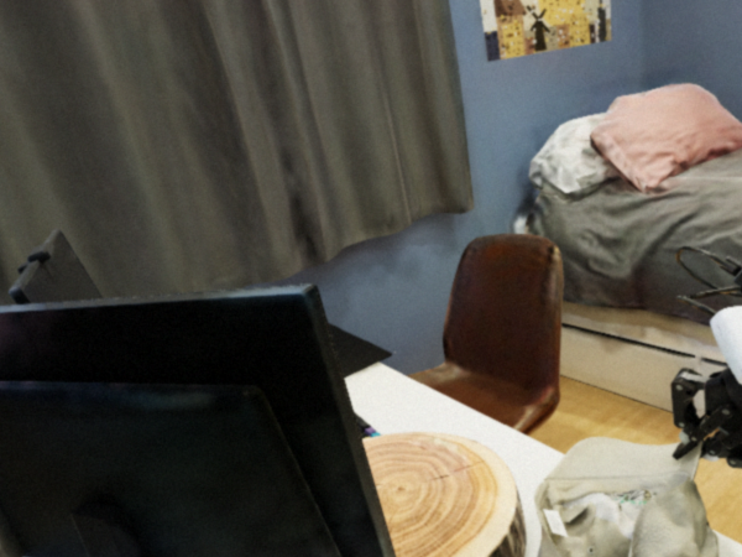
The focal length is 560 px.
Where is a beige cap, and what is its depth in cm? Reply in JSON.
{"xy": [632, 499], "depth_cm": 59.2}
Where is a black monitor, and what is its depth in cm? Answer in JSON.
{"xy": [66, 415], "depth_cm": 51.2}
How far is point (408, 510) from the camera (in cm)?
70.2
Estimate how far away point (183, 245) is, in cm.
150.8
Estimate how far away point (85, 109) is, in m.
1.274
